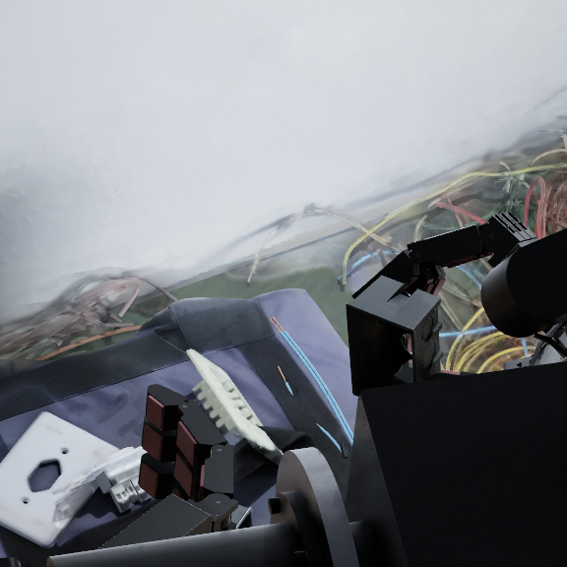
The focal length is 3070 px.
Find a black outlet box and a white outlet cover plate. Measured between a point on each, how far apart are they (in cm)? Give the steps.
Black outlet box: at (378, 358), depth ≈ 246.8 cm
White outlet cover plate: at (48, 521), depth ≈ 256.7 cm
Offset in the image plane ≈ 30.7 cm
Depth offset = 256.7 - 246.8 = 9.9 cm
Total distance = sqrt(offset in the image plane^2 + depth offset^2) = sqrt(30.7^2 + 9.9^2) = 32.3 cm
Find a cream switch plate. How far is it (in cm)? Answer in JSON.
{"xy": [225, 405], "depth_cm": 258.6}
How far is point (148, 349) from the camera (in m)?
2.698
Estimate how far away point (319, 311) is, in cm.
276.0
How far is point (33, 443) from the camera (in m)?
2.614
